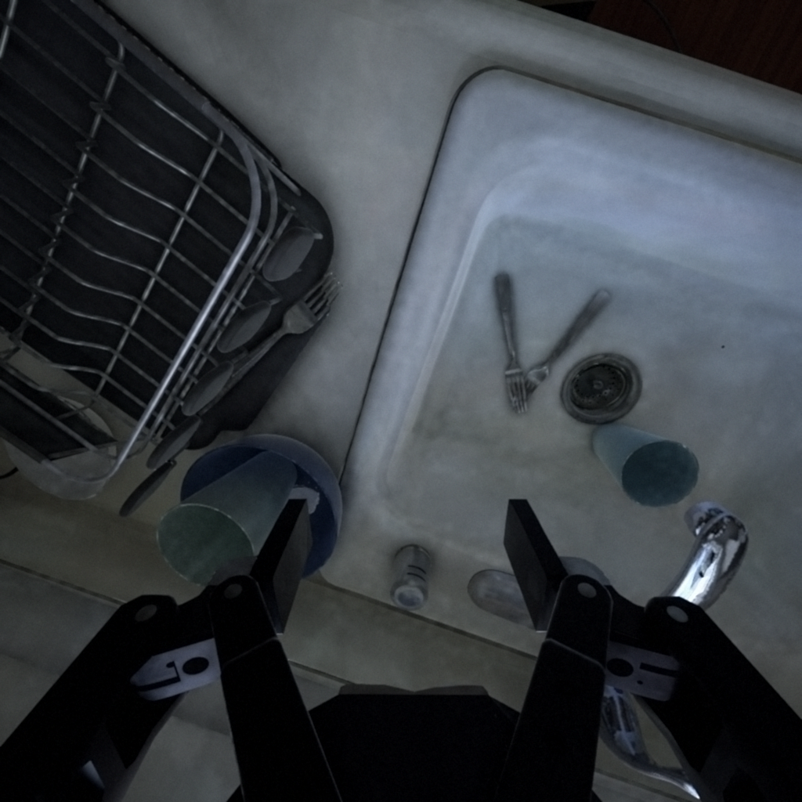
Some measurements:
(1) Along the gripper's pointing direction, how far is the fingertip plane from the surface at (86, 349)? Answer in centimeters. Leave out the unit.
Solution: 25.0
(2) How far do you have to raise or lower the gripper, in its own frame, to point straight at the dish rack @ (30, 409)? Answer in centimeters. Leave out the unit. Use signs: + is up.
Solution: -3.0
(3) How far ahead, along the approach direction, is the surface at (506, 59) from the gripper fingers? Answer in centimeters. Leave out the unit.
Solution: 22.7
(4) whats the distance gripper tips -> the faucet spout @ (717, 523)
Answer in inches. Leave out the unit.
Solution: 7.8
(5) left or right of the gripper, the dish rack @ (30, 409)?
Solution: left
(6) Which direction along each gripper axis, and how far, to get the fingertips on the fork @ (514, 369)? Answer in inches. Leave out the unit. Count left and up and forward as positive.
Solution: -6.6, -1.7, 15.5
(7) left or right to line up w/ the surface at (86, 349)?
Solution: left
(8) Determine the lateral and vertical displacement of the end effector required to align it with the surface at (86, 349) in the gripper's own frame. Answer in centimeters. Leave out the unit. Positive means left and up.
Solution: 33.7, 1.5
